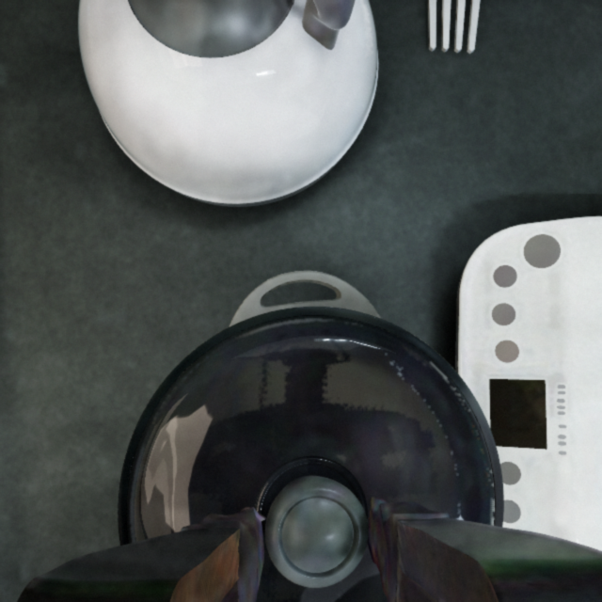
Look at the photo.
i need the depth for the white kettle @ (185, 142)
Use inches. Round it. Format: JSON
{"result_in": 8}

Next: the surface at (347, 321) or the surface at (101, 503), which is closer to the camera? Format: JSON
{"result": "surface at (347, 321)"}

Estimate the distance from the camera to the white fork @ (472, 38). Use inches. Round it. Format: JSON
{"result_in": 10}

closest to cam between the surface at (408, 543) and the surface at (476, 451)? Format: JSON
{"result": "surface at (408, 543)"}

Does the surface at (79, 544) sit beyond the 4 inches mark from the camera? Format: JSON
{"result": true}

